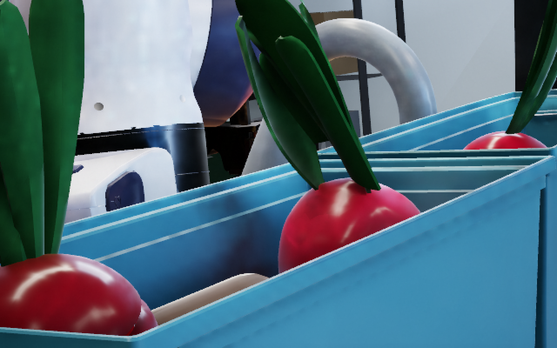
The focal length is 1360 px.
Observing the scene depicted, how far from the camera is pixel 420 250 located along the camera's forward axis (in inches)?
14.85

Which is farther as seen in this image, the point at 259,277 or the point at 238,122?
the point at 238,122

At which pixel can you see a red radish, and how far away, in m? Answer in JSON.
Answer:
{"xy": [312, 105], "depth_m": 0.430}

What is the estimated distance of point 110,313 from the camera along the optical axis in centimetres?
29.8

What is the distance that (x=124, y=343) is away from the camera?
245 millimetres

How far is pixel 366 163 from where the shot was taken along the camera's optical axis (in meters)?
0.431

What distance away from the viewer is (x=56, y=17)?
0.335m

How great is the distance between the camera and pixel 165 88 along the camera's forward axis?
0.665m

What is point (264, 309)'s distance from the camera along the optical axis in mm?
294

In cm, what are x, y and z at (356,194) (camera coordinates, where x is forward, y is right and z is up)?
(44.0, 2.5, -0.7)

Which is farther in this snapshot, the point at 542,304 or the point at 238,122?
the point at 238,122

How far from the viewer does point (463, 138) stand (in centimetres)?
65.9

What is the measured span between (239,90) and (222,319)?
514 millimetres

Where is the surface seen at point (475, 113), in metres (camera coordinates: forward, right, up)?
(0.682, 0.099, 0.030)

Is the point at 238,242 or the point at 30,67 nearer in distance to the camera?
the point at 30,67

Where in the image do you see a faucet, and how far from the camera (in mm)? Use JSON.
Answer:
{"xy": [397, 64], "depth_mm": 680}

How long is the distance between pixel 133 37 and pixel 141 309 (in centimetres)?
35.3

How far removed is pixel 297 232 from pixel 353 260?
0.113m

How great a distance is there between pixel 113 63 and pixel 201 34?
11.7cm
